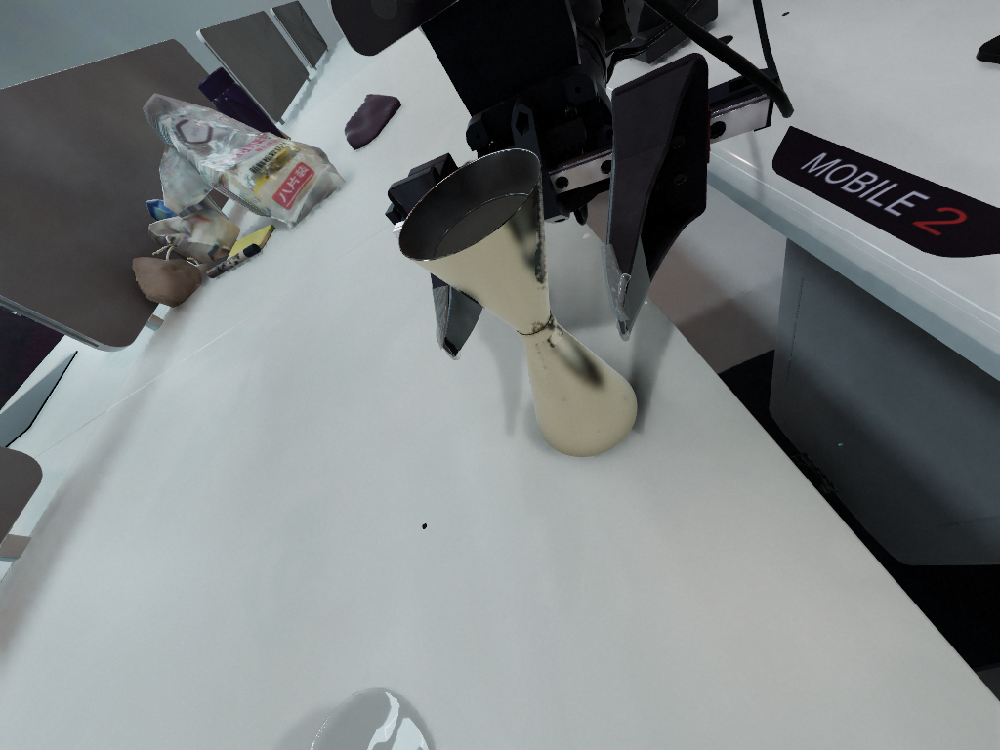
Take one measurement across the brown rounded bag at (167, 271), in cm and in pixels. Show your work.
Real size ~ 10.0 cm
Opposite edges: (144, 294), (181, 258)
Size in pixels = sqrt((181 - 144)**2 + (294 - 258)**2) = 52 px
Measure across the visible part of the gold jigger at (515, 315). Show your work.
Real size ~ 12.8 cm
Opposite edges: (456, 170), (572, 455)
Size in pixels = sqrt((572 - 456)**2 + (455 - 170)**2) = 308 px
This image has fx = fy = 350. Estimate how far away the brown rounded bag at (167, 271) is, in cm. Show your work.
Distance from the camera = focal length * real size / size in pixels = 350 * 10.0 / 52 = 67.3 cm
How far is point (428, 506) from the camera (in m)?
0.20
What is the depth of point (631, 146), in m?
0.12
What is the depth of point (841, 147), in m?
0.20
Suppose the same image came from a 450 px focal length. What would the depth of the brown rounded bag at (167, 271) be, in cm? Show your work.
Distance from the camera = focal length * real size / size in pixels = 450 * 10.0 / 52 = 86.5 cm
